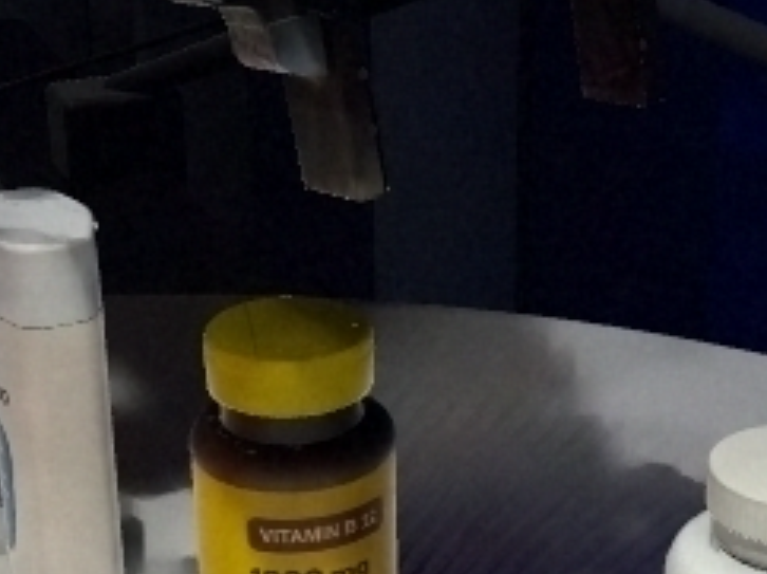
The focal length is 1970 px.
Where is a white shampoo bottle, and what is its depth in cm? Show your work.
Pixel: (68, 543)
Edges: (0, 479), (116, 469)
Size in pixels = sqrt((116 - 0)^2 + (479 - 469)^2) = 116 px
Actual size ≈ 3.2 cm
Depth = focal length * actual size / size in pixels = 1970 * 3.2 / 116 = 54.3 cm
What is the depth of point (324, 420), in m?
0.466
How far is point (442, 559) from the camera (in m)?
0.586
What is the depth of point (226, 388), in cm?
46.0
